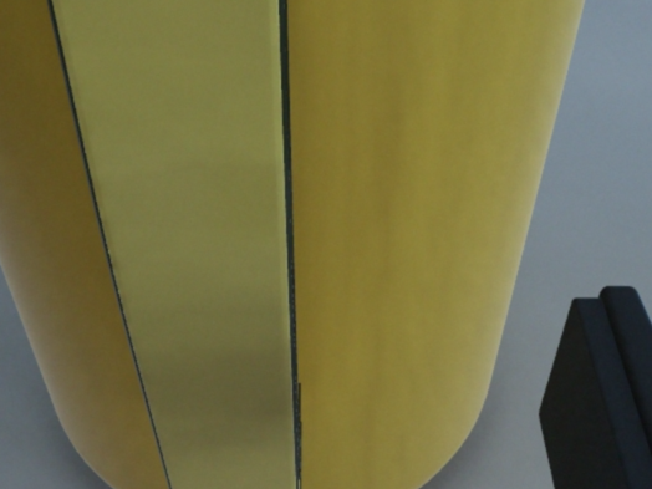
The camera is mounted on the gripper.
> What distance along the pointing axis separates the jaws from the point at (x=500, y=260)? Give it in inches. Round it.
Around 3 in
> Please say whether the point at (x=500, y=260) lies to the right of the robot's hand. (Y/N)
Y
